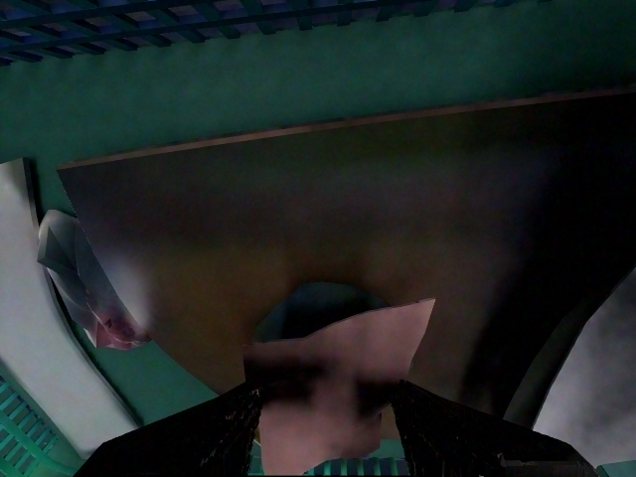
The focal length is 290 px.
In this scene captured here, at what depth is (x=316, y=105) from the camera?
0.435ft

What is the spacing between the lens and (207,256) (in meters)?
0.15

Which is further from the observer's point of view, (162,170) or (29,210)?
(29,210)

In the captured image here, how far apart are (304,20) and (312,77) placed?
21 millimetres

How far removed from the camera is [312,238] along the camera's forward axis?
0.14 m

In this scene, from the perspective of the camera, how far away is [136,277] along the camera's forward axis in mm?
154

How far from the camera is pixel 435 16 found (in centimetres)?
11.5

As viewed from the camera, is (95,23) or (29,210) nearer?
(95,23)

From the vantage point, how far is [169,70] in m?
0.13

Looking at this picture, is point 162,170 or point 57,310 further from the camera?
point 57,310

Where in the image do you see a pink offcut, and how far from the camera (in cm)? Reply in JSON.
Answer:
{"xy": [349, 397], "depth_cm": 13.0}

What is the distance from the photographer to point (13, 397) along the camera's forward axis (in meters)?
0.25

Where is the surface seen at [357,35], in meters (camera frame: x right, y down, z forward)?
(0.016, -0.082, 0.119)

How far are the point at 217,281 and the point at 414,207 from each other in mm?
105

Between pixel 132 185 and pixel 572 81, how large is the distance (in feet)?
0.64

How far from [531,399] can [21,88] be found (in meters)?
0.29

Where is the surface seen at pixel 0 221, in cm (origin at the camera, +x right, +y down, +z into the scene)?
(-17.7, -1.0, 16.4)

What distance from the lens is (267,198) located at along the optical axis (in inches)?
5.17
